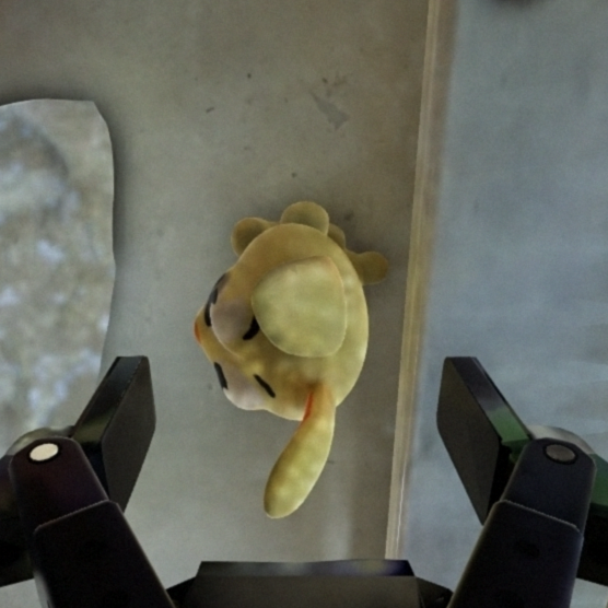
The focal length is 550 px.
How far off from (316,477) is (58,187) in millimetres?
161

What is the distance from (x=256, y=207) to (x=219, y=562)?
0.168 m

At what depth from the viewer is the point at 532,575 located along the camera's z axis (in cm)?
6.6

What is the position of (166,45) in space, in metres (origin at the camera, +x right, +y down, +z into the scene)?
(-0.051, -0.096, 0.203)

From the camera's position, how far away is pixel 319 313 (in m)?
0.114

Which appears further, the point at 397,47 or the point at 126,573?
the point at 397,47

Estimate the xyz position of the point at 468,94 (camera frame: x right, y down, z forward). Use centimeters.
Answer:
(4.3, -5.4, 14.5)

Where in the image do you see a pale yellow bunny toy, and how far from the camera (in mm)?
(287, 348), 109 mm

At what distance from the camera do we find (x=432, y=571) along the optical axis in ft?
0.678

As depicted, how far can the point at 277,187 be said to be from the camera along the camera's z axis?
223 mm

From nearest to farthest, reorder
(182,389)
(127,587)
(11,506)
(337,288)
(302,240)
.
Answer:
(127,587)
(11,506)
(337,288)
(302,240)
(182,389)

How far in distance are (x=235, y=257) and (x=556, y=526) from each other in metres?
0.179

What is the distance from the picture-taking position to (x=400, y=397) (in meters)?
0.191

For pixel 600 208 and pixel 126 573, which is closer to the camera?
pixel 126 573

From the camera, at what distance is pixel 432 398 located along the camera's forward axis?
0.179 m

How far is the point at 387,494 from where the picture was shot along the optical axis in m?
0.283

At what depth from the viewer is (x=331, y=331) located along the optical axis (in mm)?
118

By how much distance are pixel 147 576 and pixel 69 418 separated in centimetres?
21.8
